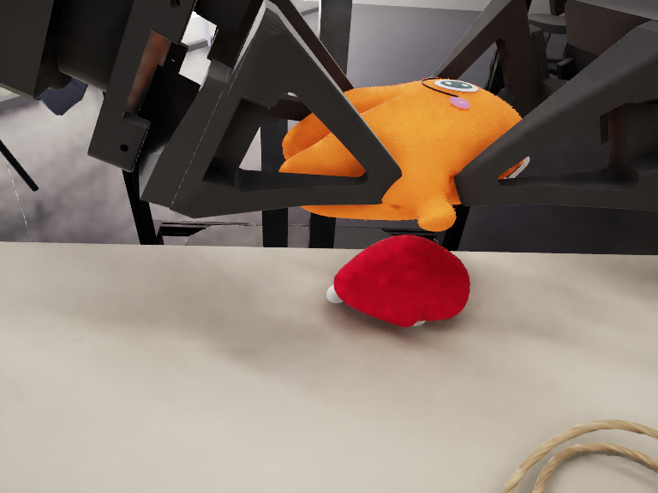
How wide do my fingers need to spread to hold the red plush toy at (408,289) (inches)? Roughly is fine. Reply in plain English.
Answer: The red plush toy at (408,289): about 3 inches.
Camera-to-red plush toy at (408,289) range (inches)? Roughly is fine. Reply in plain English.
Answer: About 9 inches.
